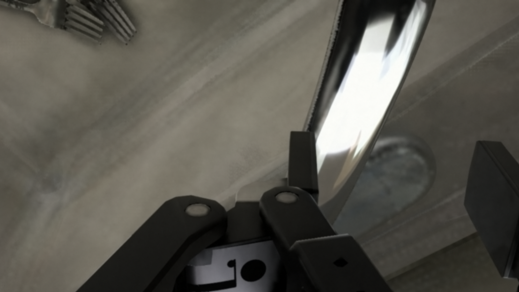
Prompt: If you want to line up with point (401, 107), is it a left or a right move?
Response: right

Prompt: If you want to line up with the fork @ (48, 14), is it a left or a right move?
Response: left

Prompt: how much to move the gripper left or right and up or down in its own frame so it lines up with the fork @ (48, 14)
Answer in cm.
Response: left 24.7cm and down 2.9cm

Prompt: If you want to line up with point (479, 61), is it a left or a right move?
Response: right

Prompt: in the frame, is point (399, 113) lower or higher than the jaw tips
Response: higher

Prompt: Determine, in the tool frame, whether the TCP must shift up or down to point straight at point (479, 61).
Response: down

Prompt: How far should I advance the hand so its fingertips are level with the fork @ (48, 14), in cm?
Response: 36.5cm

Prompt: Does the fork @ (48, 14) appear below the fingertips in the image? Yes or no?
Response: no

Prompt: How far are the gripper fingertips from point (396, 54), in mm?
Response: 32mm

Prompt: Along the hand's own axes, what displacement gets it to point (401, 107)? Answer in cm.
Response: right 3.7cm, down 4.6cm and forward 17.7cm

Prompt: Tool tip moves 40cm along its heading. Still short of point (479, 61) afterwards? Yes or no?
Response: no

